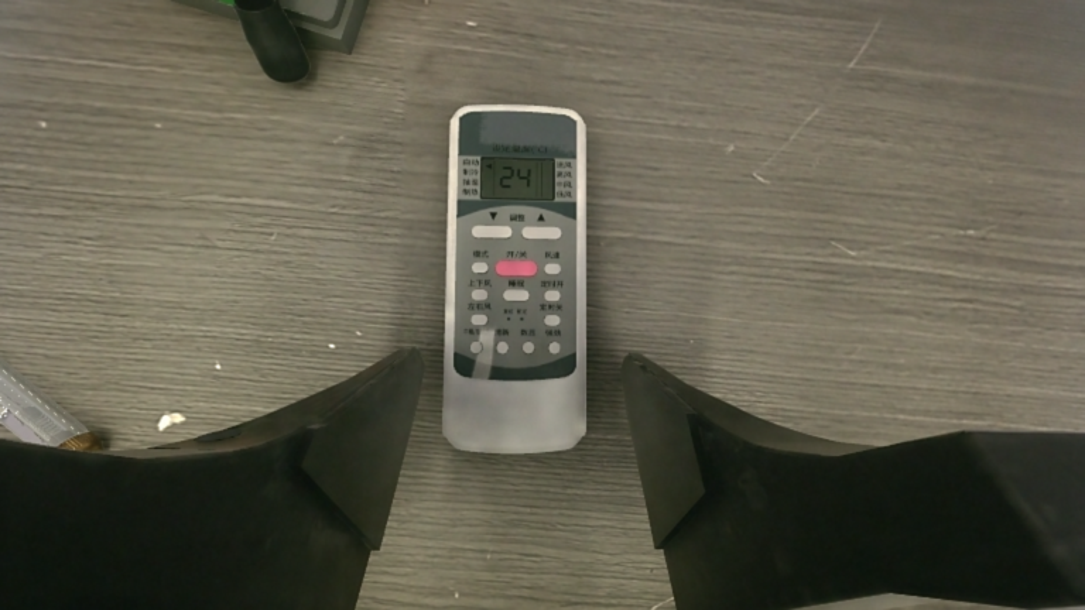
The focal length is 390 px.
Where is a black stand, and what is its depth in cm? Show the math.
Position in the image: (273, 31)
Opposite edges: (251, 48), (293, 27)
Size in pixels = √((293 - 251)² + (48 - 27)²) = 47 px
Real size ≈ 1.7 cm
Depth = focal length · real size / size in pixels = 390 · 1.7 / 47 = 14.1 cm
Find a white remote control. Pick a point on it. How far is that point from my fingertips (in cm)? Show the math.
Where the fingertips would meet: at (521, 345), depth ≈ 14.1 cm
White remote control: at (531, 311), depth ≈ 14.7 cm
Ahead = object depth - fingertip depth = 14.7 - 14.1 = 0.6 cm
Right of the fingertips ≈ 0.4 cm
Down from the fingertips ≈ -1.2 cm
Distance = √(ahead² + right² + down²) = √(0.6² + 0.4² + (-1.2)²) = 1.4 cm
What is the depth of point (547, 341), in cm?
14.7
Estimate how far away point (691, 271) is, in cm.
16.9
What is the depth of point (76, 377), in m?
0.154
